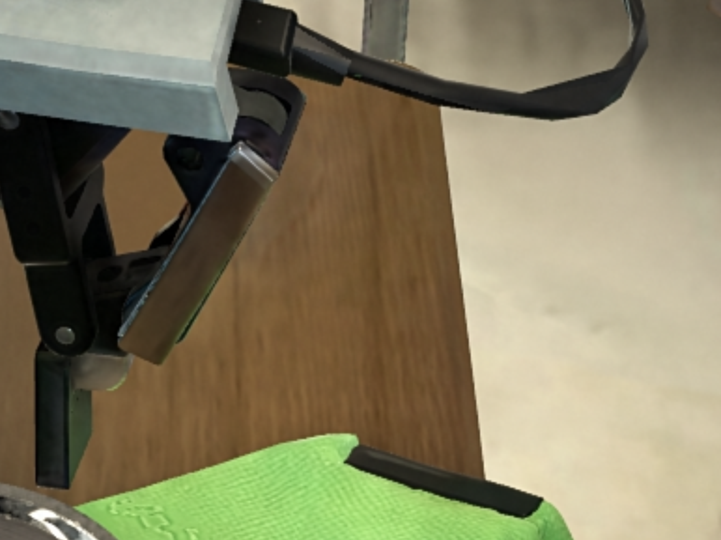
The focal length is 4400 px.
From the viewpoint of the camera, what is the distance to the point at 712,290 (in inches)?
94.74

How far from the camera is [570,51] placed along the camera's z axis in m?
2.60

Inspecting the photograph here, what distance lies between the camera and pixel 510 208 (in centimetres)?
245.9

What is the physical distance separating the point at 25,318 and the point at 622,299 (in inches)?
49.80

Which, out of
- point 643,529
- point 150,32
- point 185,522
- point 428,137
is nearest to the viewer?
point 150,32

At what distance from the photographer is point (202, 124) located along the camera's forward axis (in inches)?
30.74

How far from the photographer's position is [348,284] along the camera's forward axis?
3.836 feet

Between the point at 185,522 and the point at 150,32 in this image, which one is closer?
the point at 150,32

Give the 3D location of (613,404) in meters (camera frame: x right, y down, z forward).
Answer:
(0.133, 0.071, 2.317)

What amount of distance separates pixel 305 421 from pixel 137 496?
5.5cm

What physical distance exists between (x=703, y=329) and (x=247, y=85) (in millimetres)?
1492

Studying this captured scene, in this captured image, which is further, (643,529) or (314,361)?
(643,529)

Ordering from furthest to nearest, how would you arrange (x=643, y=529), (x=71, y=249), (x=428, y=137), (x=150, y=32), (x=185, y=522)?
(x=643, y=529), (x=428, y=137), (x=185, y=522), (x=71, y=249), (x=150, y=32)

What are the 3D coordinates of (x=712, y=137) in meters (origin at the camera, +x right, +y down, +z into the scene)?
(0.202, -0.076, 2.530)

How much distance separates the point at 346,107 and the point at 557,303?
115.6 centimetres

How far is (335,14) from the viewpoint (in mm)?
2614

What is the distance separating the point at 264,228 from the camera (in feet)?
3.90

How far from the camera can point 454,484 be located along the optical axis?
109.2cm

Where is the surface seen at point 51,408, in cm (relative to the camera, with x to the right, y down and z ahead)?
(-6.6, 2.9, 93.7)

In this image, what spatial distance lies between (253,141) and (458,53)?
1706 mm

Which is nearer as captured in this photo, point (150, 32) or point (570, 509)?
point (150, 32)

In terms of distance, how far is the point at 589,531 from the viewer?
2.23 metres

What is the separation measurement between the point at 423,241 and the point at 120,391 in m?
0.11
